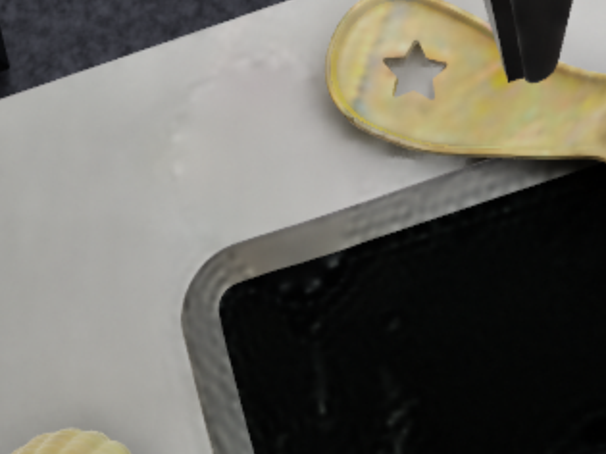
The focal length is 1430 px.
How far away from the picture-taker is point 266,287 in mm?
255

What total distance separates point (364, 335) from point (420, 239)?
20 mm

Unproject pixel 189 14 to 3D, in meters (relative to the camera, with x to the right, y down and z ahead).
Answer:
(-0.077, -0.145, 0.985)

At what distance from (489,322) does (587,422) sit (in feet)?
0.08

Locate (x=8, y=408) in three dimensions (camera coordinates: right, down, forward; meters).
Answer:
(-0.054, 0.034, 0.265)

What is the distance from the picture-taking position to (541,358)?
0.793 ft

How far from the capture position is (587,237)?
0.802 feet

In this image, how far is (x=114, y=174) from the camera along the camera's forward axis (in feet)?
0.89

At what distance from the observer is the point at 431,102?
10.13 inches

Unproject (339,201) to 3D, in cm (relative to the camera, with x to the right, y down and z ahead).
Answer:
(0.7, -0.5, 26.0)

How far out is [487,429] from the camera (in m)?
0.24

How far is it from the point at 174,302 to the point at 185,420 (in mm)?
22

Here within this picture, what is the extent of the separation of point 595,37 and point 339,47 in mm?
46

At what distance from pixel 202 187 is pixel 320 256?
0.03 m

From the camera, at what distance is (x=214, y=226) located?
0.26m

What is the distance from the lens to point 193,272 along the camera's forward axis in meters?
0.26

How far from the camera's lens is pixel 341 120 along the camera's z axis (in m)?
0.26
